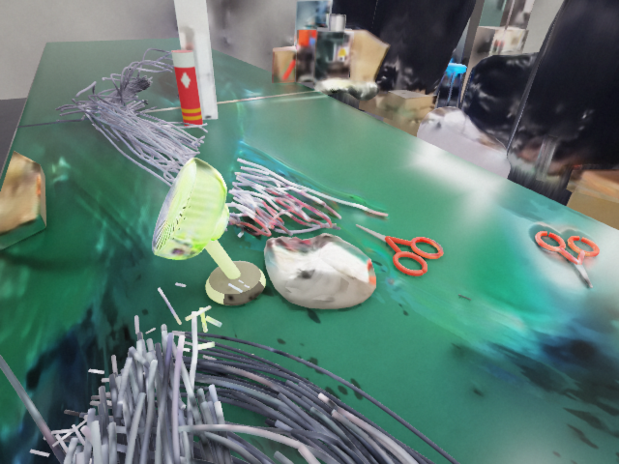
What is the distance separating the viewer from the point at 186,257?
0.414 m

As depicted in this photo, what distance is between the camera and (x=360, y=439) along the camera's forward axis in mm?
227

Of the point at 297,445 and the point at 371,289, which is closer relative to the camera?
the point at 297,445

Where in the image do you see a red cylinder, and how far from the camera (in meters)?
[183,72], 1.019 meters

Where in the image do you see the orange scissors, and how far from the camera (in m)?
(579, 267), 0.564 m

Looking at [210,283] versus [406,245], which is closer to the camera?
[210,283]

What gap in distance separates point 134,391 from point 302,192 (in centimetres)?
50.7

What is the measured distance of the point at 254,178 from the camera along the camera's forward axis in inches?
27.80

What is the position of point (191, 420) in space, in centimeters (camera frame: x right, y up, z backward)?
(-7.5, -11.9, -22.8)

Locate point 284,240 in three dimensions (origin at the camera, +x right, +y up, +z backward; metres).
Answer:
(-0.039, -0.013, -0.565)

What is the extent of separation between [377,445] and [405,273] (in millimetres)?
344

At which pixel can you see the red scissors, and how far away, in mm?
(427, 255), 574 mm

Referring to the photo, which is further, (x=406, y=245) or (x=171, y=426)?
(x=406, y=245)

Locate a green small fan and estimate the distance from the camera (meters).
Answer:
(191, 233), 0.386 meters

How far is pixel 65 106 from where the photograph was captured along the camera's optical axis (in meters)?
0.861

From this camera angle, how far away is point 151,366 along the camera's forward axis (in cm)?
23.6

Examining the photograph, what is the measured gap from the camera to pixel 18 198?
64.6cm

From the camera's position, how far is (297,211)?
0.652m

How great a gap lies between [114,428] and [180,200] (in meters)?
0.252

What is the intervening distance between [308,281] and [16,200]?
0.556 meters

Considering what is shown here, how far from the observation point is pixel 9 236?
56.6 cm
